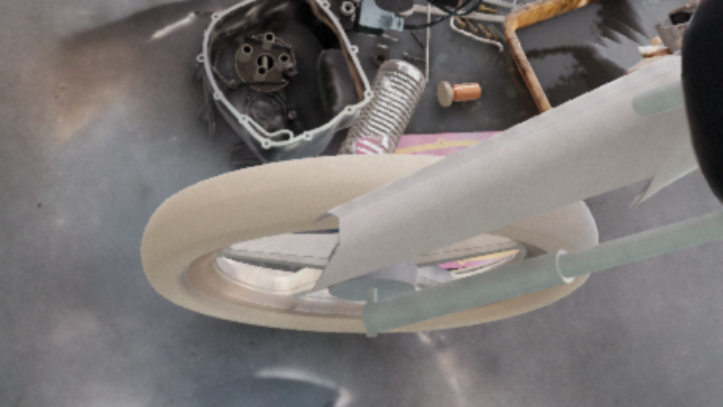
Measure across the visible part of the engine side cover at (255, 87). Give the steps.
True size ≈ 25.3 cm
Endpoints: (197, 114), (350, 45)
Size in the image = √((350 − 197)² + (114 − 45)²) = 168 px
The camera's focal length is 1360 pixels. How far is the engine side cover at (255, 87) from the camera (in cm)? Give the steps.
Distance from the camera = focal length × true size / size in the image = 1360 × 25.3 / 168 = 204.8 cm
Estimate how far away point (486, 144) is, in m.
1.454
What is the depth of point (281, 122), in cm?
208.6
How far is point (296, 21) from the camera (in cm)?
215.9
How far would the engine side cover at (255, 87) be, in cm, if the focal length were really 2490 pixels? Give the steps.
Distance from the camera = focal length × true size / size in the image = 2490 × 25.3 / 168 = 375.0 cm
